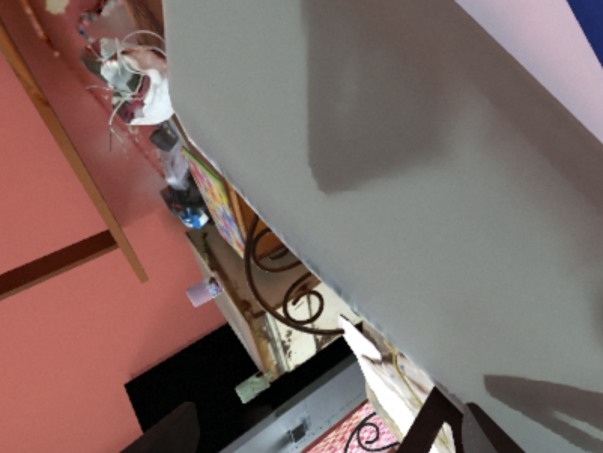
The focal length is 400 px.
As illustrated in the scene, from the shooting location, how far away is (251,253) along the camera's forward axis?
82.1 cm

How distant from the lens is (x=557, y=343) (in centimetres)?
7.5

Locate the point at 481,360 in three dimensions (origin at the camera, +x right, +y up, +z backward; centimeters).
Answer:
(5.3, -3.9, -11.2)

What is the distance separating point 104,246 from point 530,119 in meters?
1.532

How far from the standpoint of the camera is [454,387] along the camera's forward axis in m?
0.143

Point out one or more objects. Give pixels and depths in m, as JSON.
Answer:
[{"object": "chair", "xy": [250, 252], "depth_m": 0.818}, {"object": "colourful floral rectangle", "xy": [206, 188], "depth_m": 1.295}, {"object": "long white garment", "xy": [390, 372], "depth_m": 0.795}]

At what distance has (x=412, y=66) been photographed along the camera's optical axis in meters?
0.067

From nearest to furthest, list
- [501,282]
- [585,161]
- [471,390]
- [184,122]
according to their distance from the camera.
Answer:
[585,161] < [501,282] < [471,390] < [184,122]

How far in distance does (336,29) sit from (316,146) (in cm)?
4.1

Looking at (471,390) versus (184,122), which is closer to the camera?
(471,390)

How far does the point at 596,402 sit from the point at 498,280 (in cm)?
3.2

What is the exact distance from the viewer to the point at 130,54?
0.901 metres

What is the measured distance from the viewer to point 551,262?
0.062 metres

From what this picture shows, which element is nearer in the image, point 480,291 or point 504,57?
point 504,57

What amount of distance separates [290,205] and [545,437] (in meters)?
0.116

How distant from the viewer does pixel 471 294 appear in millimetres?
92

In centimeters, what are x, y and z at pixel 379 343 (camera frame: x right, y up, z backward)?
(17.1, -25.0, -85.2)

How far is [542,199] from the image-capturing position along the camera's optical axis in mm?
59
